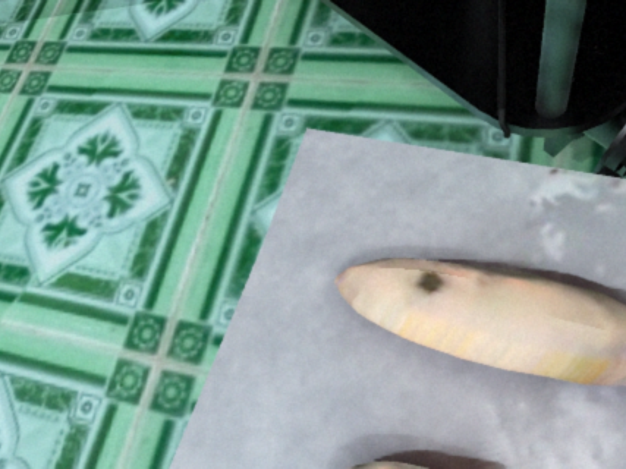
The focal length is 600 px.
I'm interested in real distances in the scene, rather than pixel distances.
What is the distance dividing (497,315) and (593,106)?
0.28 meters

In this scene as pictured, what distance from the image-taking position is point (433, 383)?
0.20m

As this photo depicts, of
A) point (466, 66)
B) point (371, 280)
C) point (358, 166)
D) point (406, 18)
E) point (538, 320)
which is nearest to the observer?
point (538, 320)

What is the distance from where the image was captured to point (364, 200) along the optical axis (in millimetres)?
236

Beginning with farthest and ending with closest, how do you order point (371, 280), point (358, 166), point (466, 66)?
point (466, 66) → point (358, 166) → point (371, 280)

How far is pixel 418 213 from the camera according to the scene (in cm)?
22.7

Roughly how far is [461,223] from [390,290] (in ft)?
0.15

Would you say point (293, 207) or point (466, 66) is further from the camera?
point (466, 66)

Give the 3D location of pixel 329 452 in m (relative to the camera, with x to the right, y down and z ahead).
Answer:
(0.005, 0.073, 0.201)

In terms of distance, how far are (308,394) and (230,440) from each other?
3.2cm

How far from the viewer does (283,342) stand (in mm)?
221

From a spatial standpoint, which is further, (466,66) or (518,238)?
(466,66)

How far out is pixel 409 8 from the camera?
0.47 m

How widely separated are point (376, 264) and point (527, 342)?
54 millimetres

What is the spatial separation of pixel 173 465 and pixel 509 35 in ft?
1.21

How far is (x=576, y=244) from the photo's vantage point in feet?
0.68

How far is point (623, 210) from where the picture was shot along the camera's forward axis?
0.678 feet

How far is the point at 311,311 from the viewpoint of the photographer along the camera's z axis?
223 millimetres

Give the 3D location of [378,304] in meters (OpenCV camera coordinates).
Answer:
(0.022, 0.023, 0.194)

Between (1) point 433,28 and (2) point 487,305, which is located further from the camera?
(1) point 433,28

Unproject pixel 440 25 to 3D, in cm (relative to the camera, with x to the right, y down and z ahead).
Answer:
(9.7, -15.9, 45.3)

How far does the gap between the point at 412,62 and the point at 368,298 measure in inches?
11.71

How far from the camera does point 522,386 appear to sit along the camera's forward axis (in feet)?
0.63
